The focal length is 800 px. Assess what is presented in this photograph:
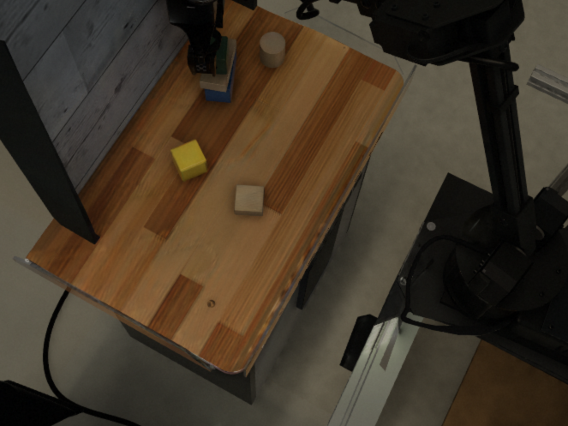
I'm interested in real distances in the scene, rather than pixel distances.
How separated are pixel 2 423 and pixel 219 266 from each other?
257 millimetres

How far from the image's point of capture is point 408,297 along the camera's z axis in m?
0.725

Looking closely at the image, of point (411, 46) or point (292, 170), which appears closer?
point (411, 46)

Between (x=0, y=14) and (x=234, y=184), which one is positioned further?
(x=234, y=184)

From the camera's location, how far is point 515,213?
2.111 ft

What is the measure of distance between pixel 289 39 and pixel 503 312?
406 mm

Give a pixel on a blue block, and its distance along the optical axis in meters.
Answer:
[226, 99], 0.900 meters

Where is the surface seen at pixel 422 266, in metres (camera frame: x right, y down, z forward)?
(0.141, 0.054, 0.811)

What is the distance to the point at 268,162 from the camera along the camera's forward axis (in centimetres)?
88.6

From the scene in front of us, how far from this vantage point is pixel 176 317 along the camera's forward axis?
2.691 ft

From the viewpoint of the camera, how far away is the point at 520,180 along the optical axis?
0.626 metres

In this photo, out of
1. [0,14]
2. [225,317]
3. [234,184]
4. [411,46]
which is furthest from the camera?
[234,184]

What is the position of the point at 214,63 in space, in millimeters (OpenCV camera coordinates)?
(-70, -152, 808)

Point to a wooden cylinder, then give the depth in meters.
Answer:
(277, 54), 0.903 meters

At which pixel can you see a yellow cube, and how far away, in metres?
[193, 166], 0.850 metres

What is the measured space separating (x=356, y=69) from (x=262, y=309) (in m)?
0.307

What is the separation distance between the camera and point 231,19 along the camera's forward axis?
0.952m

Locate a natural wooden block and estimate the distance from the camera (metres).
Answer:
(251, 201), 0.853 metres

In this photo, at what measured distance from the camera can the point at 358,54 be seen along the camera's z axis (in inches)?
36.97

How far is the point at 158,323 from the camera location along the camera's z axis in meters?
0.817

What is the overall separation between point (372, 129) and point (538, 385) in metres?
0.526
